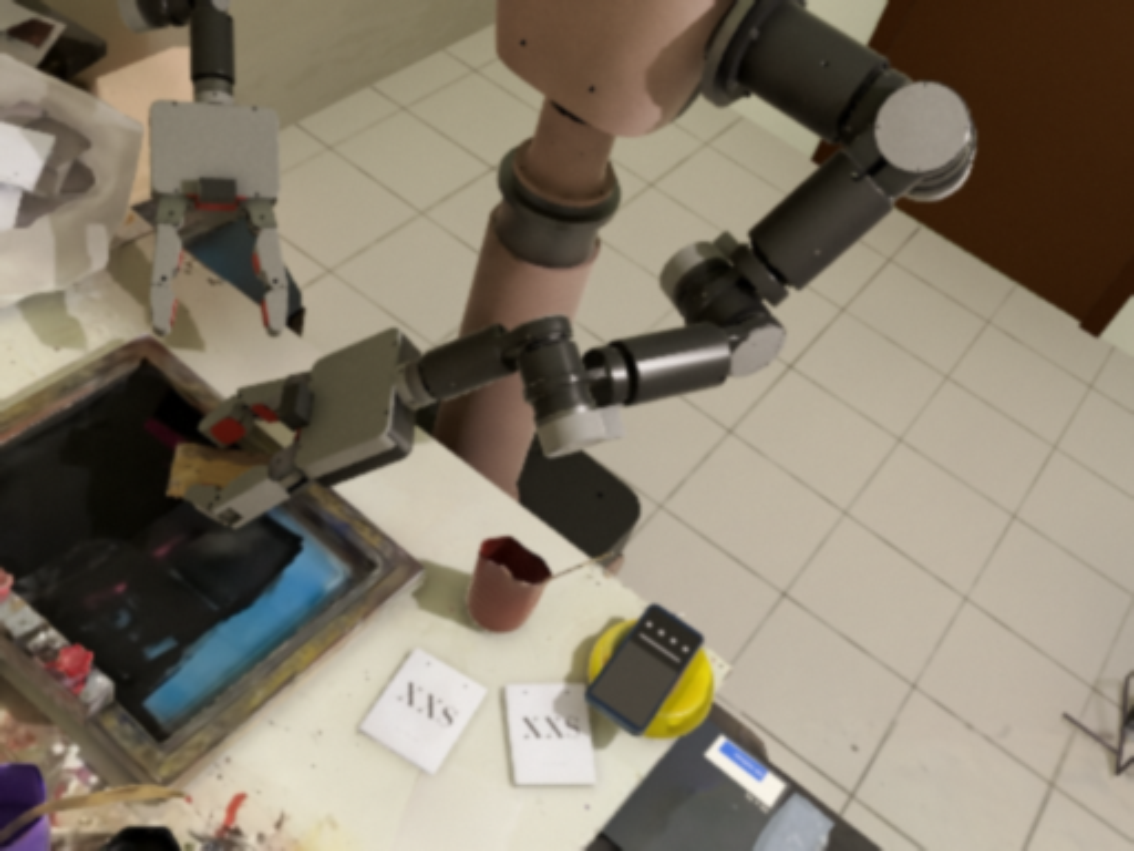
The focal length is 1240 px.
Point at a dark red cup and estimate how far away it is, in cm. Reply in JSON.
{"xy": [506, 581], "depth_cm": 131.0}
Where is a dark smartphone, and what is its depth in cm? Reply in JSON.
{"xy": [663, 657], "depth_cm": 134.7}
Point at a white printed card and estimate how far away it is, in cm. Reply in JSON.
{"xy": [430, 725], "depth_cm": 127.3}
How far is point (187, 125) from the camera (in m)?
1.43
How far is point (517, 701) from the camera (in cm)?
131.5
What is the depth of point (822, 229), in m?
1.23
